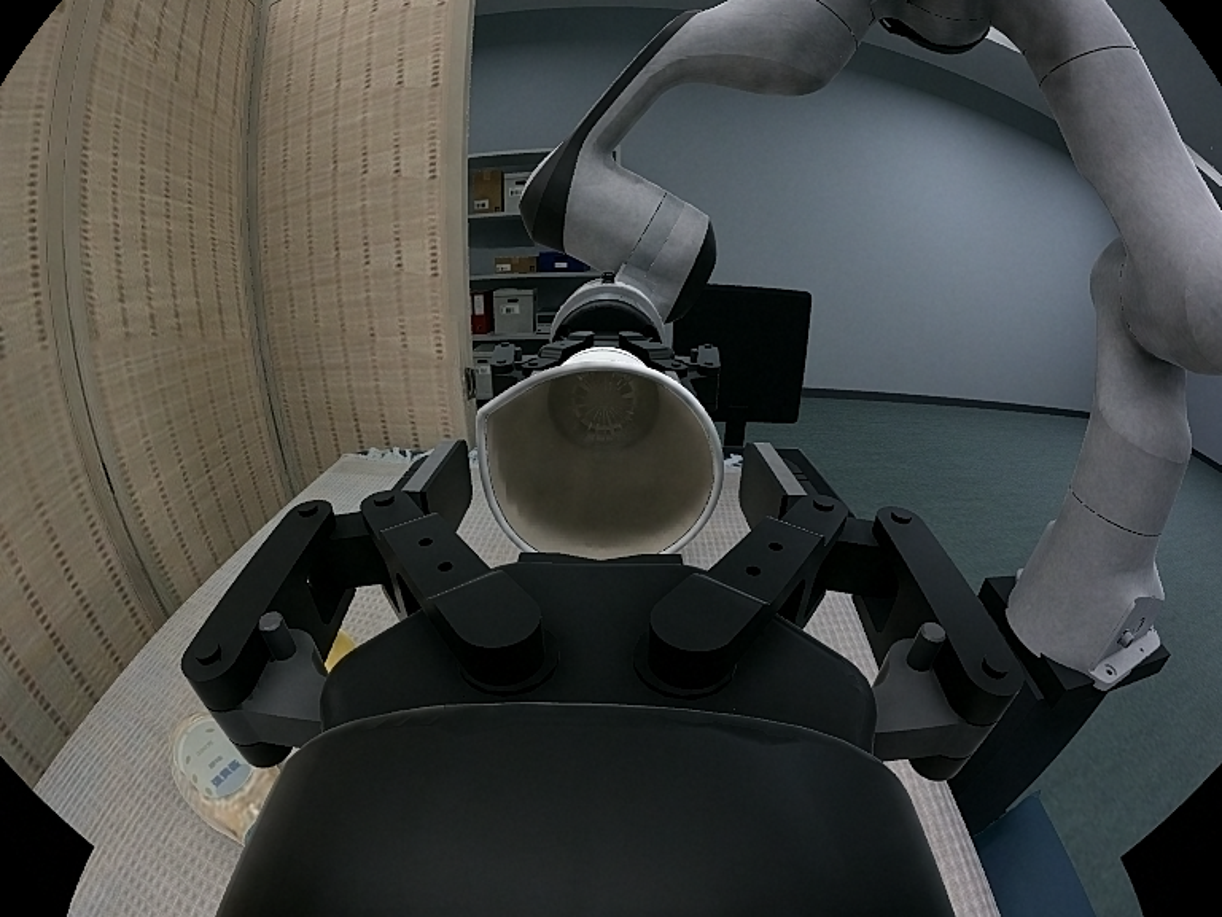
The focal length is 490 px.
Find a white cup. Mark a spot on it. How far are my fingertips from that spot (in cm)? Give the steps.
Where the fingertips would meet: at (605, 461), depth ≈ 15.6 cm
White cup: at (629, 427), depth ≈ 23.0 cm
Forward = object depth - fingertip depth = 23.0 - 15.6 = 7.4 cm
Right of the fingertips ≈ 1.0 cm
Down from the fingertips ≈ -1.5 cm
Straight-line distance = sqrt(forward^2 + right^2 + down^2) = sqrt(7.4^2 + 1.0^2 + (-1.5)^2) = 7.6 cm
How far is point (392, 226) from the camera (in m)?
0.68
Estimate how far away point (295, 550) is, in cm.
8.5
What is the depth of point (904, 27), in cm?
27.8
